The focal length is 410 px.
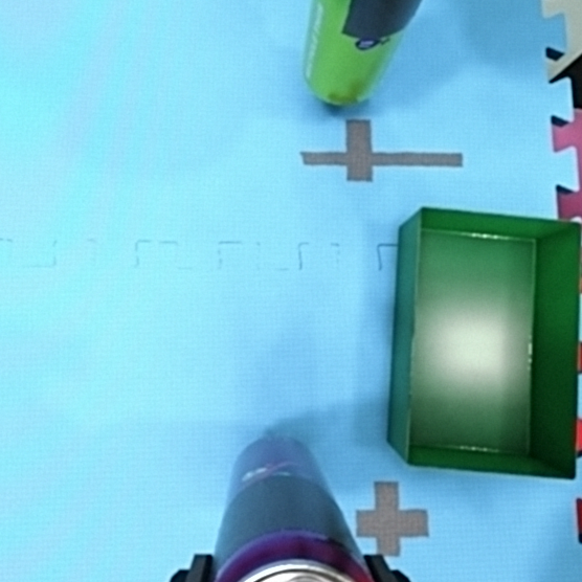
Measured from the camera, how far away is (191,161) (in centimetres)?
30.7

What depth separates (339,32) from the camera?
0.221 meters

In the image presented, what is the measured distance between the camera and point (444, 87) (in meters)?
0.328

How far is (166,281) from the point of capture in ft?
0.976

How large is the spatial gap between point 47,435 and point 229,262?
17.8cm

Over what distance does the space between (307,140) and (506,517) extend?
0.307 meters

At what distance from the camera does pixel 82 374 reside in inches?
11.27

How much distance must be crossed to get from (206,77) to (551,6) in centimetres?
83.0

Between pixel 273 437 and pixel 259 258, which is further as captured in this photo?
pixel 259 258

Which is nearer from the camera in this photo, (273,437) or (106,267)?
(273,437)

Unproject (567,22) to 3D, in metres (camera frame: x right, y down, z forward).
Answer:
(0.517, -0.505, 0.807)

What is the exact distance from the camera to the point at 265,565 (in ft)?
0.400

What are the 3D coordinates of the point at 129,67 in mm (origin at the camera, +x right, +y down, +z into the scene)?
(-126, -173, 311)

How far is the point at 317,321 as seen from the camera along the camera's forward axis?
0.303 m

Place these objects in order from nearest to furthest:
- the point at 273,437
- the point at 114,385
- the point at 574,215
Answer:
the point at 273,437
the point at 114,385
the point at 574,215

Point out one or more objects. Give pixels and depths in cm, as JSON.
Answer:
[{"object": "green tray", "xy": [522, 336], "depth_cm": 31.2}]

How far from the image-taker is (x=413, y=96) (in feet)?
1.069

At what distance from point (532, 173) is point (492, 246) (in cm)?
6.7
